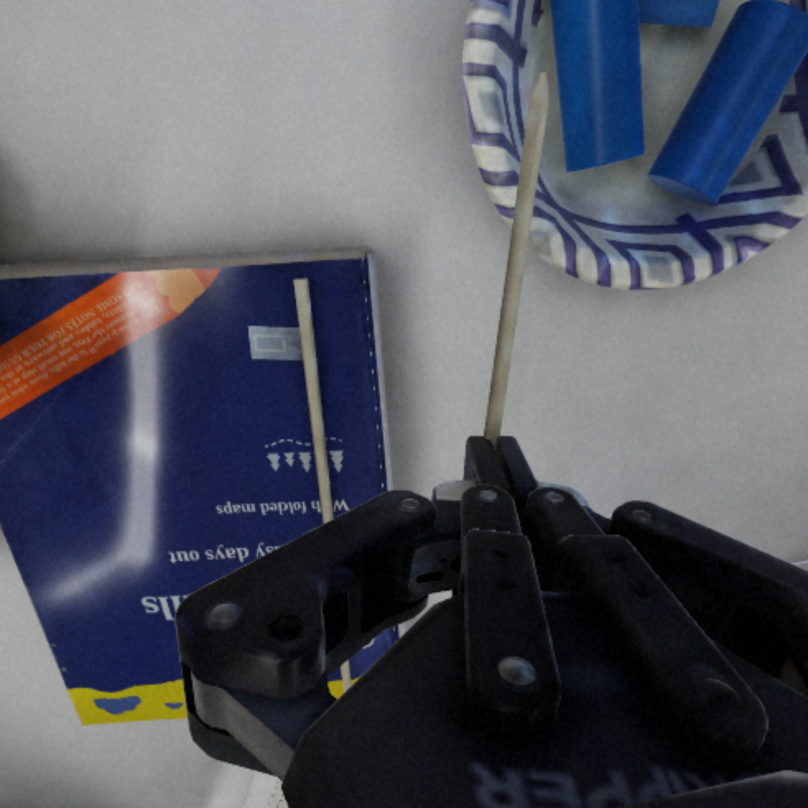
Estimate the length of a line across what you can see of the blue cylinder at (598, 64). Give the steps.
Physical span ~ 2.9 cm
Endpoints: (556, 68), (639, 61)
Span in pixels = sqrt((639 - 556)**2 + (68 - 61)**2) = 83 px
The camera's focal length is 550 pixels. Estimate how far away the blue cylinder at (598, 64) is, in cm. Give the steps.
Depth = focal length * physical span / span in pixels = 550 * 2.9 / 83 = 19.2 cm
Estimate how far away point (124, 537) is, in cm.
26.2
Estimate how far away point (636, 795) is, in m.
0.065
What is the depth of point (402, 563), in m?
0.120
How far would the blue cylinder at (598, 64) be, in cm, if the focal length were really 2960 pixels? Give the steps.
Depth = focal length * physical span / span in pixels = 2960 * 2.9 / 83 = 103.4 cm
